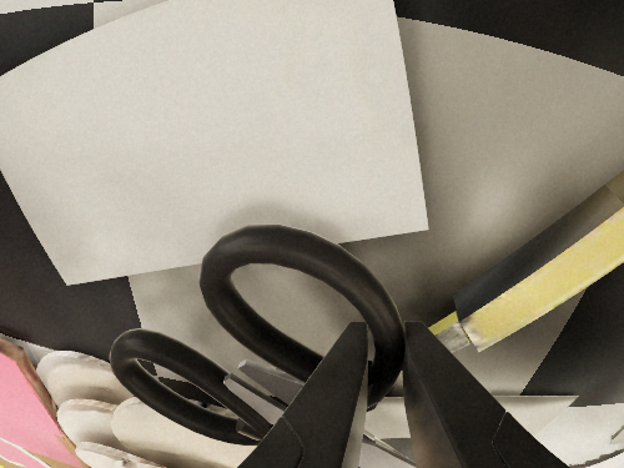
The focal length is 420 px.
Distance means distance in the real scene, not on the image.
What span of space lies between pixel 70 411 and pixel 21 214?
0.093m

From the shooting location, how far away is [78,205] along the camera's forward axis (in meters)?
0.104

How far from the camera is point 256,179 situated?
0.095 metres

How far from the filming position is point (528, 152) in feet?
0.285

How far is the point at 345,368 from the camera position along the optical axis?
0.234ft

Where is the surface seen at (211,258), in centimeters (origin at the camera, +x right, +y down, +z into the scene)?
(-1.9, 0.5, 7.7)

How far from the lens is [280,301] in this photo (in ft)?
0.392

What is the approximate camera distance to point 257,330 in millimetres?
87

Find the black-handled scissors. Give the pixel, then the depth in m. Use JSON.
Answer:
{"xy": [262, 247], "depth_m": 0.073}

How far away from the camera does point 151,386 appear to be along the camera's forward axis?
11.0 centimetres

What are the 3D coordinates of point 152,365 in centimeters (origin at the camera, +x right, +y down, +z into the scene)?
(-6.1, 4.9, 14.5)

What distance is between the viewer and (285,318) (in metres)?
0.123

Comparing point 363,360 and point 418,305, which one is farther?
point 418,305

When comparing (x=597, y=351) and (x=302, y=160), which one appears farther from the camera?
(x=597, y=351)

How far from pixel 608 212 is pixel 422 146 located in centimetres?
4.9

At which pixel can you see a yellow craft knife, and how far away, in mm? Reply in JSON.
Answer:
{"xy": [567, 246], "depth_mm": 87}

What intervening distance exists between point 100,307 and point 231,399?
6.2 cm

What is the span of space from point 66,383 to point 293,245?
0.495 ft

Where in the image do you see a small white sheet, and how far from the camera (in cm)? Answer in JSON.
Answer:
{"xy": [232, 129], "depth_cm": 8.8}
